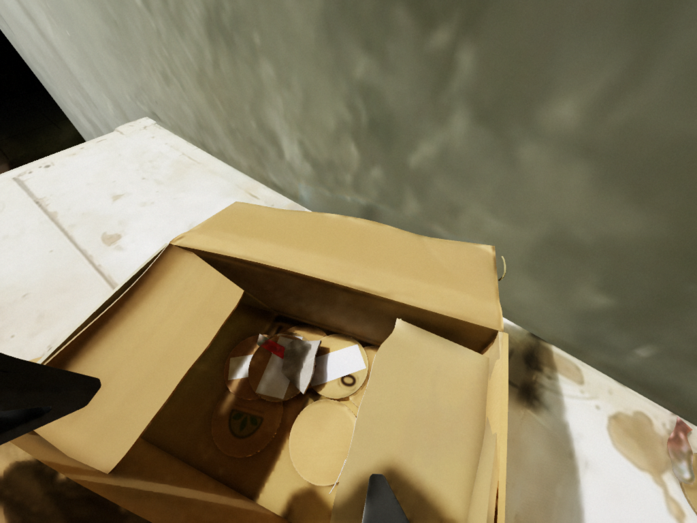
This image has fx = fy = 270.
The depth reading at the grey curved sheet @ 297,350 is 9.3 in.
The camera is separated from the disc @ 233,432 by 8.3 in.
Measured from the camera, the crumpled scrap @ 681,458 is 8.1 in away.
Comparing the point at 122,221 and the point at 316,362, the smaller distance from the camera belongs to the point at 316,362.
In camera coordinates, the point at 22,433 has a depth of 4.2 in.
